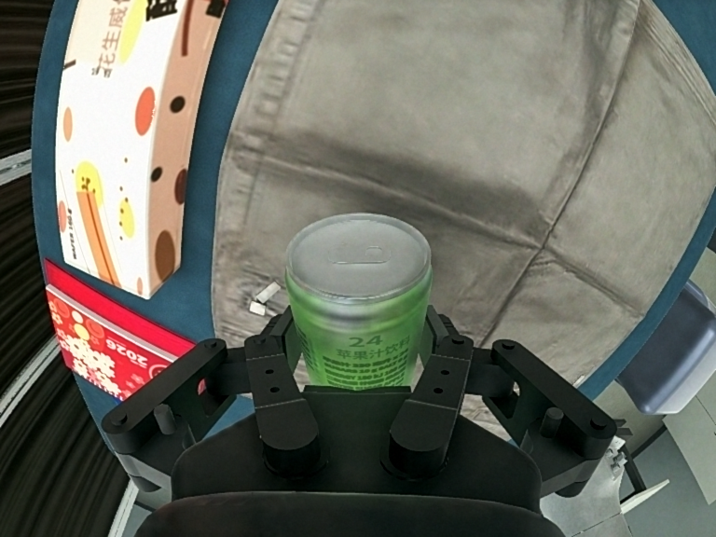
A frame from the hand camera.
Please identify which of the green drink can at [343, 324] and the red desk calendar at [84, 327] is nearest the camera.
The green drink can is closest.

Now find how far the green drink can at [343, 324] is from the red desk calendar at [84, 327]. Give it in centimeters.
~32.3cm

How far is the surface at [92, 352] from me, looking through this camera? Give it in centimeters.
It's 25.6cm away.

i need the depth for the surface at [371, 364]
Give it in centimeters.
Roughly 11.2cm.

Roughly how far is the surface at [92, 352] from the surface at [270, 454] in the actual scene? Give it in centimeters.
35.7cm

What's the straight distance from the surface at [371, 364] over to the surface at [462, 199]? Give it in centimeters.
Straight line: 12.2cm.

How much is the distance from the surface at [475, 37] to the surface at [550, 342]? Give it in centimeters.
Around 25.5cm.

Which is at a greater distance from the camera, the surface at [436, 530] or the surface at [475, 37]?
It's the surface at [475, 37].

